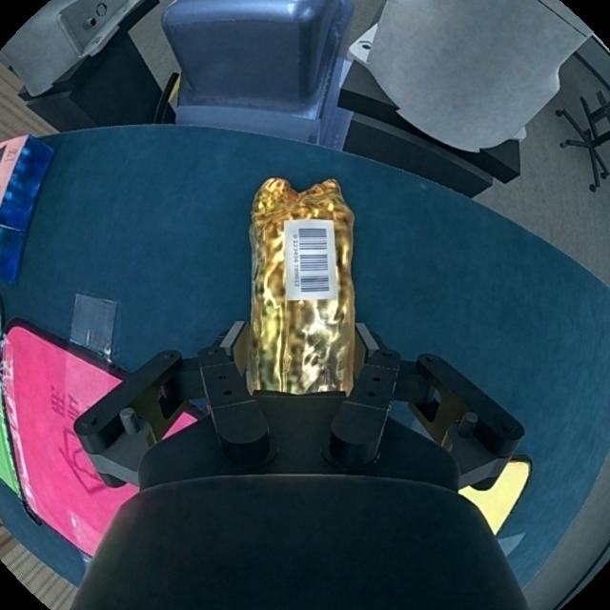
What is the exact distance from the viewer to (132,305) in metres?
0.178

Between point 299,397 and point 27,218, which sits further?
point 27,218

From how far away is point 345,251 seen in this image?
0.133m

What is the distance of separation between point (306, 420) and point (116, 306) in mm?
183

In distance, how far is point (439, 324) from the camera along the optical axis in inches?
7.28

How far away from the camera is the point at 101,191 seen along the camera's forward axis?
0.586 ft

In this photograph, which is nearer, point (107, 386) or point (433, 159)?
point (107, 386)

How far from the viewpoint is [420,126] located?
16.7 cm

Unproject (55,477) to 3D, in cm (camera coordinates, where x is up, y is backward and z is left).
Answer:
(-18.9, -16.7, 27.4)

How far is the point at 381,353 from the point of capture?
11.2 cm

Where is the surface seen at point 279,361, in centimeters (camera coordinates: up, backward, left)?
(-2.6, -12.3, 1.2)

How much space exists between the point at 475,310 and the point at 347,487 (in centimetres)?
20.7

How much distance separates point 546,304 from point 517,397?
3.65 inches

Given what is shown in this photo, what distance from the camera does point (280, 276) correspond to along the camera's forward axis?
0.130m

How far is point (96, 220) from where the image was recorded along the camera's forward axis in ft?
0.584

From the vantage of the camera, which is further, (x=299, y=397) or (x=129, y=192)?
(x=129, y=192)

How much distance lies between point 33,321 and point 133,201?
0.162m
